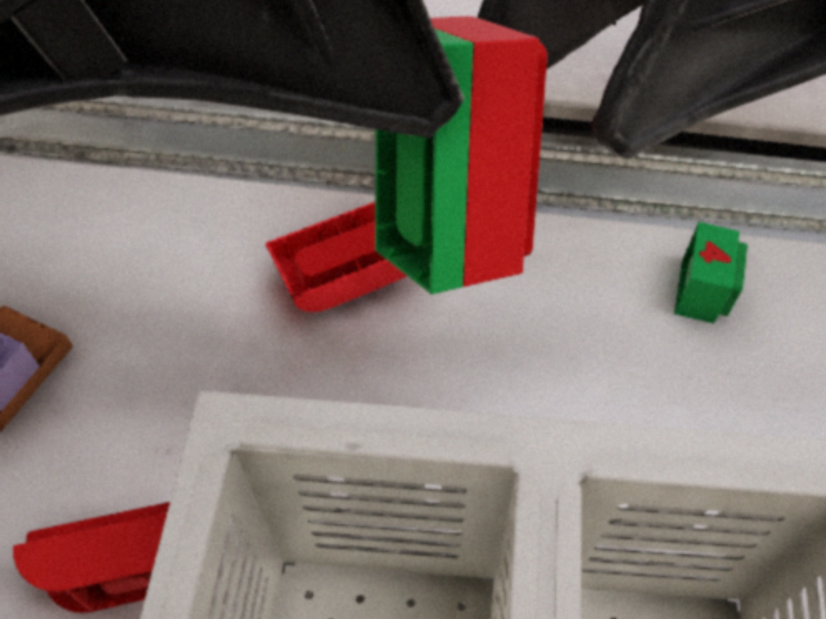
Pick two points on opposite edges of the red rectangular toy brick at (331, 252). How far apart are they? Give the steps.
True size ≈ 3.7 cm
Opposite edges: (319, 222), (351, 299)
Size in pixels = √((351 - 319)² + (299 - 222)²) = 83 px
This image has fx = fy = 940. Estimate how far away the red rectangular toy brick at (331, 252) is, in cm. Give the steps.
Depth = focal length × true size / size in pixels = 940 × 3.7 / 83 = 41.9 cm
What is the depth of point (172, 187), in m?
0.443
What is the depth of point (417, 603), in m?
0.329
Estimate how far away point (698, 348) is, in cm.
42.4
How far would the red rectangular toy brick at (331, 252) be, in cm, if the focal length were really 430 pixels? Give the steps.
Depth = focal length × true size / size in pixels = 430 × 3.7 / 83 = 19.2 cm
